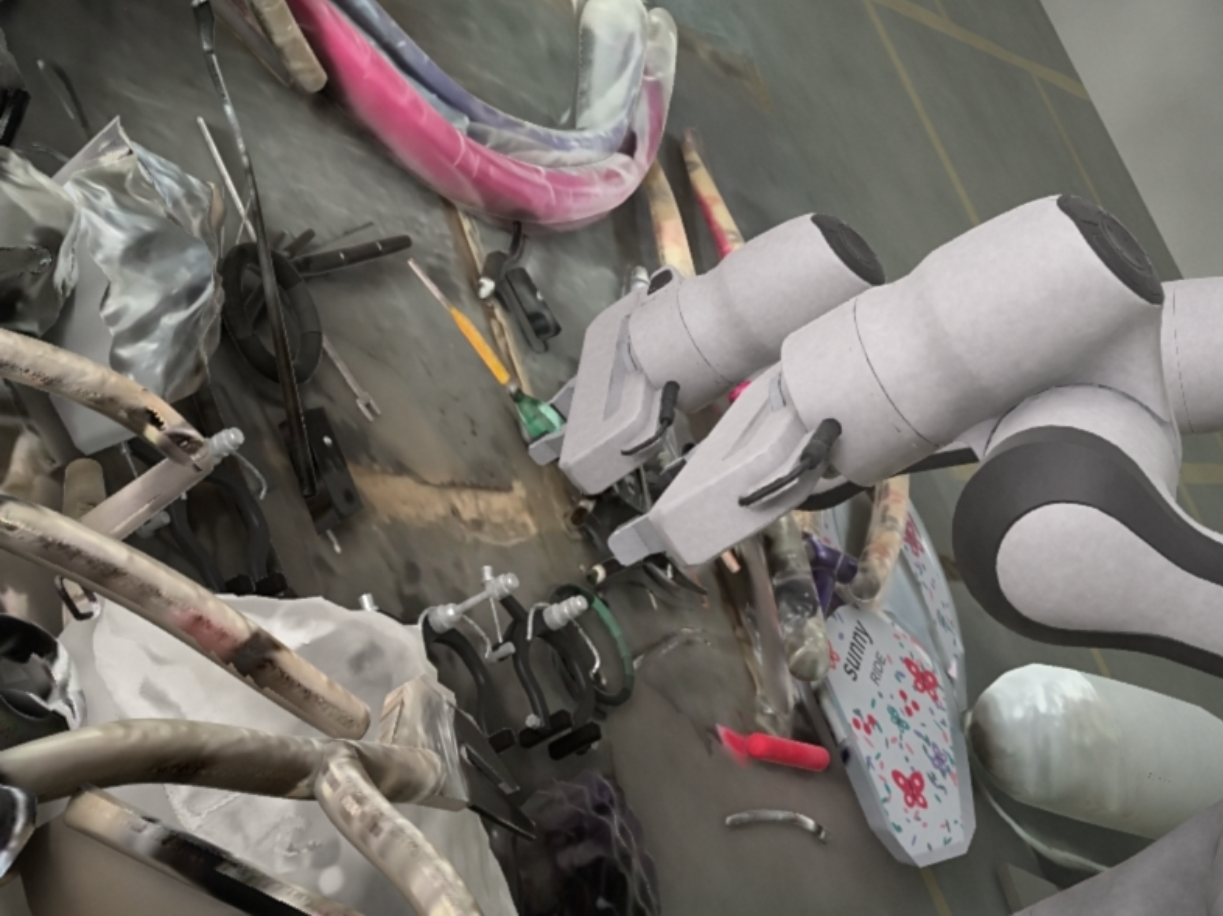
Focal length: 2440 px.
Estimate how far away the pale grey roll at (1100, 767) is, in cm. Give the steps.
Real size ≈ 14.3 cm
Opposite edges: (1086, 822), (1124, 683)
Apparent size = sqrt((1124 - 1086)^2 + (822 - 683)^2) = 144 px
Depth = focal length * real size / apparent size = 2440 * 14.3 / 144 = 242.3 cm
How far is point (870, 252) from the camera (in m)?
1.77
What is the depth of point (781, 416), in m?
1.20
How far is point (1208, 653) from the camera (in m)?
1.13
